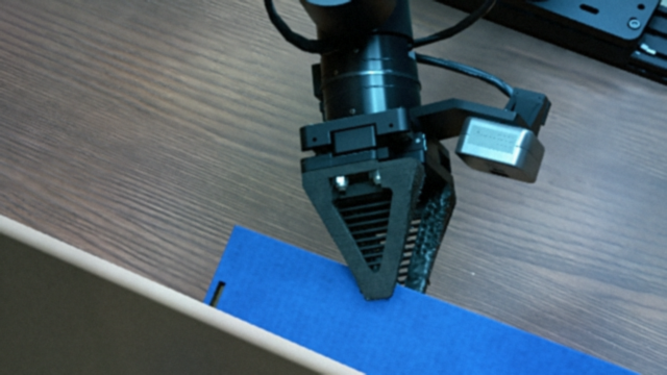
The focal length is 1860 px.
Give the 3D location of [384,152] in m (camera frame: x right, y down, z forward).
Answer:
(0.028, -0.019, 1.036)

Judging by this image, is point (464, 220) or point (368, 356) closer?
point (368, 356)

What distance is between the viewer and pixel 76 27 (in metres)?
1.506

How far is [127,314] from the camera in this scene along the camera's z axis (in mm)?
368

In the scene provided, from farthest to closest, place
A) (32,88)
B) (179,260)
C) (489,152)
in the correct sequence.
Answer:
(32,88), (179,260), (489,152)

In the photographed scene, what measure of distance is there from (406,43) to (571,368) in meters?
0.219

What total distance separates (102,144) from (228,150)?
9.8cm

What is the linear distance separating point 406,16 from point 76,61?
46.3 cm

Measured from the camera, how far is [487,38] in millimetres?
1486

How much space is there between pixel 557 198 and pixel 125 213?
32.5 centimetres

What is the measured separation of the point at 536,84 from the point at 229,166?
0.250 meters

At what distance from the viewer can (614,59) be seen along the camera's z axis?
145.3 centimetres

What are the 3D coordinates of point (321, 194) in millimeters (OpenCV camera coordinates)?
(-7, 4, 1044)

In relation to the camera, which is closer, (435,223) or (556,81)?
(435,223)

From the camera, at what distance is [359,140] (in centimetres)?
103.8

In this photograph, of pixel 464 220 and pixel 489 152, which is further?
pixel 464 220

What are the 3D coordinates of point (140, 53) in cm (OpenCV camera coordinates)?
(-15.5, -10.7, 148.8)

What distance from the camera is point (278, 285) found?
106.0 centimetres

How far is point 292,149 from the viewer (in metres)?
1.429

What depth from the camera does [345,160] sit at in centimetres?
104.1

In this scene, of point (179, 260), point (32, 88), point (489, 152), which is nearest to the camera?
point (489, 152)

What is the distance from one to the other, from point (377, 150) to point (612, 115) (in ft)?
1.462

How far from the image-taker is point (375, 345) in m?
1.034
